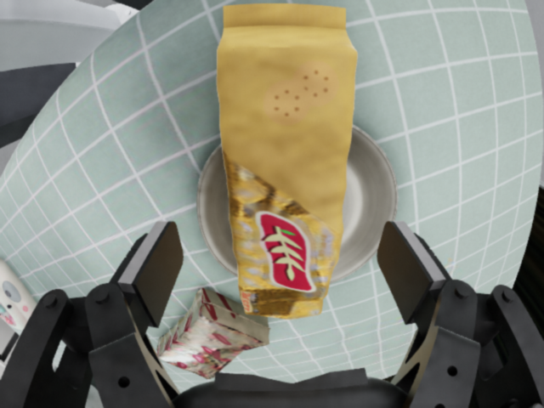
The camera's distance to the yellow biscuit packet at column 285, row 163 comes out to 10 cm.
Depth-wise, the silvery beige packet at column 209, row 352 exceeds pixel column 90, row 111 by 9 cm.
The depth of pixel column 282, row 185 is 11 cm.
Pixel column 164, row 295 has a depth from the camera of 8 cm.
